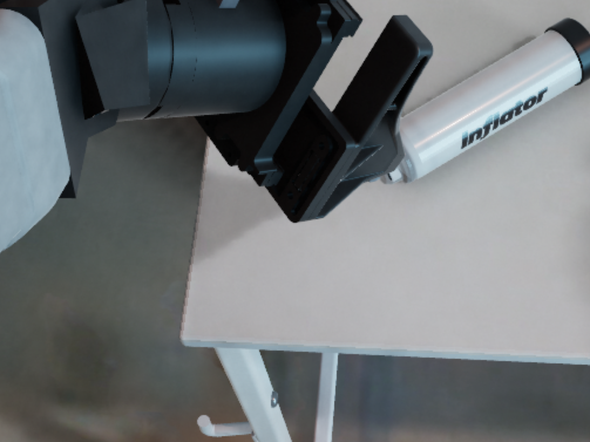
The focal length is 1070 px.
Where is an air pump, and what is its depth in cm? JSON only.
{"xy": [536, 82], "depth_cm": 60.0}
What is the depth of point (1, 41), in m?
0.261
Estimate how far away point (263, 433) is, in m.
0.791
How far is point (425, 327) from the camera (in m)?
0.579
